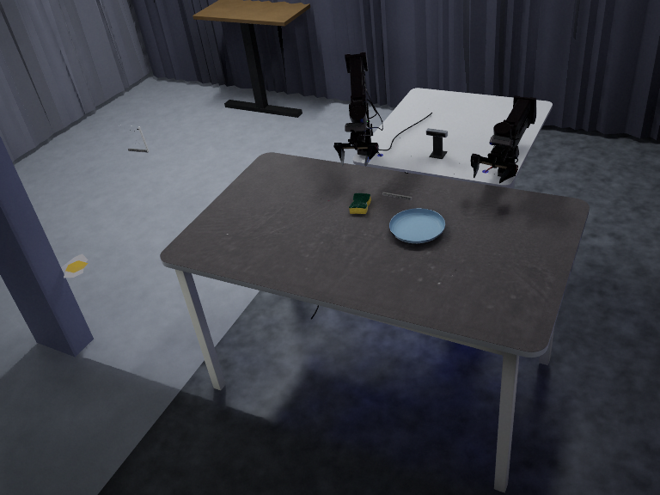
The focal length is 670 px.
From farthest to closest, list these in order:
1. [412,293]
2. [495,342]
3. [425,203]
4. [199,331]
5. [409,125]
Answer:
[409,125] → [199,331] → [425,203] → [412,293] → [495,342]

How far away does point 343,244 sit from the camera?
2.380 metres

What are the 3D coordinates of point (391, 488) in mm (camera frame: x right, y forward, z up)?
(224, 2448, -879)

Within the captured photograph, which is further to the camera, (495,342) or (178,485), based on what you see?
(178,485)

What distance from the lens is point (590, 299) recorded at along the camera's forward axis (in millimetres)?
3096

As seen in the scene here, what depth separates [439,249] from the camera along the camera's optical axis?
2297 mm

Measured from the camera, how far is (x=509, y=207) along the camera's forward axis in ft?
8.019

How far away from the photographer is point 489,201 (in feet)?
8.161

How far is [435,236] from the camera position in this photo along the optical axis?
2313mm

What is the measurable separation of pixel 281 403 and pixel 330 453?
33.3 centimetres

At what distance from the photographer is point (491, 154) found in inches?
95.49

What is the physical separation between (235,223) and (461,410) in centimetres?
116.3

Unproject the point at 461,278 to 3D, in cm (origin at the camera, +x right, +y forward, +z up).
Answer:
(42.6, 216.7, -10.1)

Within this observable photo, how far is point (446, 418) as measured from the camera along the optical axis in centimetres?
266.5

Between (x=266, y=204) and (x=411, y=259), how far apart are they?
66.8 centimetres

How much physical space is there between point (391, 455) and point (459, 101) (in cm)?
163.3

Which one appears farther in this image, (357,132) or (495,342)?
(357,132)
